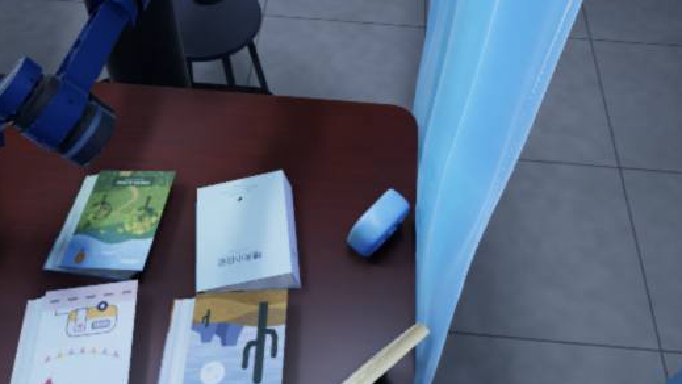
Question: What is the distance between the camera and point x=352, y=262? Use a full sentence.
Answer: Point x=352, y=262 appears at a camera distance of 979 mm.

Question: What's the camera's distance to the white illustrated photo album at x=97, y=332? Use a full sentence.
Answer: The picture puts the white illustrated photo album at x=97, y=332 at a depth of 865 mm.

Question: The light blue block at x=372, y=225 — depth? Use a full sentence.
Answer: The distance from the camera to the light blue block at x=372, y=225 is 914 mm.

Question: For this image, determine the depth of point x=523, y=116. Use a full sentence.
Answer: The camera sees point x=523, y=116 at a depth of 442 mm.

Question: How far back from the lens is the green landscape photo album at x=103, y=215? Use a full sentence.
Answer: Judging by eye, the green landscape photo album at x=103, y=215 is 983 mm from the camera.

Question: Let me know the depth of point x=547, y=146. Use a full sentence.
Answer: The camera sees point x=547, y=146 at a depth of 2111 mm.

